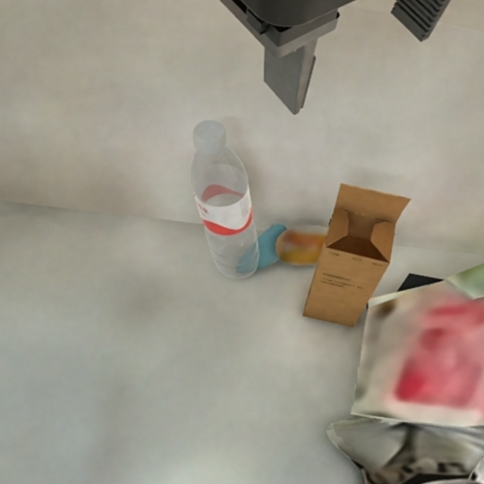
**Question:** gripper aperture needed for the cardboard box?
A: 6.6 cm B: 11.6 cm
**Answer:** A

**Question:** Estimate the distance from the camera to the cardboard box.
A: 45.8 cm B: 21.7 cm C: 10.3 cm D: 96.5 cm
**Answer:** A

**Question:** Camera-to-clear water bottle near (220, 220) range?
A: 48.1 cm B: 27.4 cm
**Answer:** A

